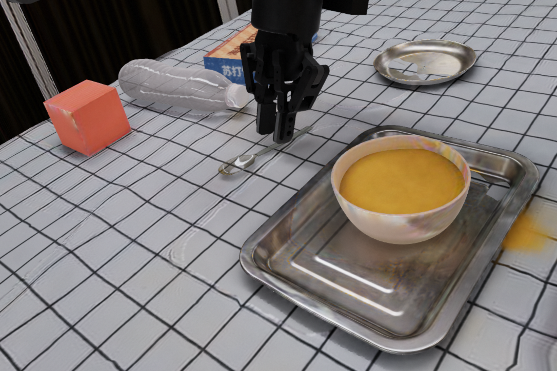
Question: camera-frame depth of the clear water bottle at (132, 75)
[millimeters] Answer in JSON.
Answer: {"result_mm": 754}

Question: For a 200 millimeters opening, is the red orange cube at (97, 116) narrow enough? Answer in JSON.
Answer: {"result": true}

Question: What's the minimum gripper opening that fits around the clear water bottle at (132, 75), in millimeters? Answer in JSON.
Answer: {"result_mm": 56}

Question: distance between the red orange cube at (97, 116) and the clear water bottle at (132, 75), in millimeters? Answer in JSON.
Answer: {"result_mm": 106}

